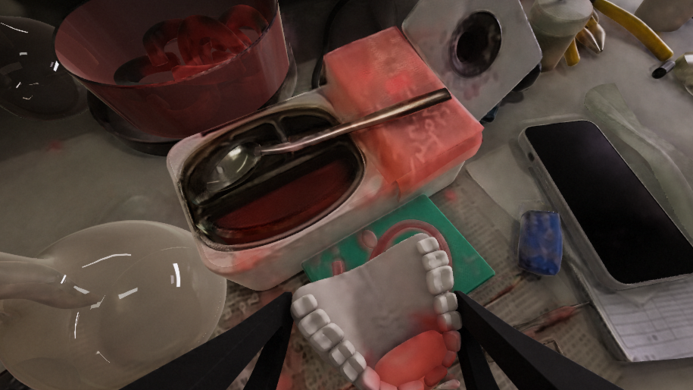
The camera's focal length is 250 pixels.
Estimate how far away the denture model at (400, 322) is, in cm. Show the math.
Real size: about 6.2 cm
Opposite edges: (321, 359), (456, 297)
Size in pixels = sqrt((456 - 321)^2 + (359 - 297)^2) = 149 px
Distance = focal length * real size / size in pixels = 250 * 6.2 / 149 = 10.4 cm
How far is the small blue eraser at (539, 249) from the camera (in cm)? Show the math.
Real size: about 4.8 cm
Opposite edges: (537, 274), (544, 211)
Size in pixels = sqrt((544 - 537)^2 + (274 - 211)^2) = 63 px
Distance = focal length * real size / size in pixels = 250 * 4.8 / 63 = 19.0 cm
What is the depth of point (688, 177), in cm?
20.9
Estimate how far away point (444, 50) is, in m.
0.19
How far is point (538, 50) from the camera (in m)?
0.20
